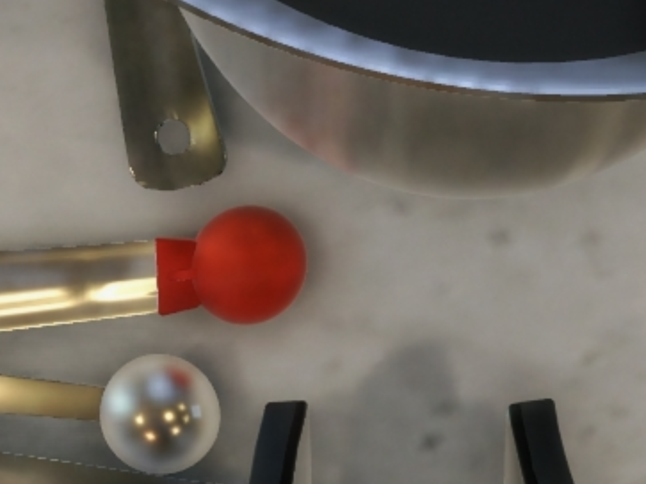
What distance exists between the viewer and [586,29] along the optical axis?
20.8 cm

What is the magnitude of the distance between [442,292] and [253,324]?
35 mm

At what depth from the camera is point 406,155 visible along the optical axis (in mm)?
126

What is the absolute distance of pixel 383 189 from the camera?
0.21 meters

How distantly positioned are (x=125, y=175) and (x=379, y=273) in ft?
0.17

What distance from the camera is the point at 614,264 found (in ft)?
0.69

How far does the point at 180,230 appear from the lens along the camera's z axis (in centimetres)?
21.6

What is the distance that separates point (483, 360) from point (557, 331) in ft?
0.05

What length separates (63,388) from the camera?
0.709 feet

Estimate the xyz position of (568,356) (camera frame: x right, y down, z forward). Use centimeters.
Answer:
(4.5, 2.1, 21.1)

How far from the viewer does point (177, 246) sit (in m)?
0.21

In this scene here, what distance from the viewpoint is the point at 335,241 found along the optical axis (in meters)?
0.21

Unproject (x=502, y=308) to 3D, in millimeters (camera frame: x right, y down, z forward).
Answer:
(33, 12, 212)

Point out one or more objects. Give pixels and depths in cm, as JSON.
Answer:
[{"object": "small steel measuring spoon", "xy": [161, 433], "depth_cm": 20.7}, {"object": "metal utensil", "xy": [152, 75], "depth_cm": 21.3}]

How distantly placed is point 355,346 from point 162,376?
0.04 m
